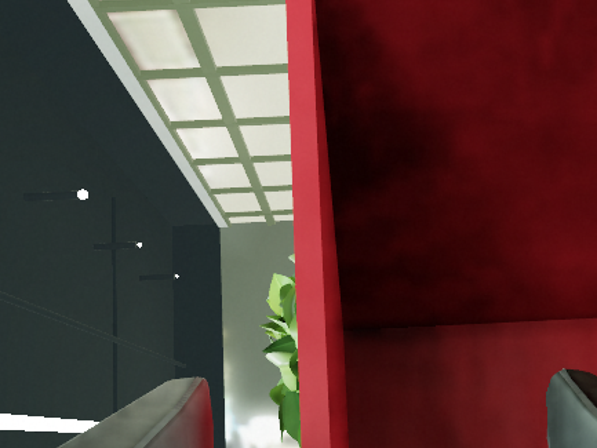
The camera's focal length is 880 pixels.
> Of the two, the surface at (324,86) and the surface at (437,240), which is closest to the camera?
surface at (324,86)
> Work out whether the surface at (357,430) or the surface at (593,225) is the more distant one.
surface at (357,430)
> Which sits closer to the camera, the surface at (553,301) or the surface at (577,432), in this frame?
surface at (577,432)
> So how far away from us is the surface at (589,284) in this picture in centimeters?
29.1
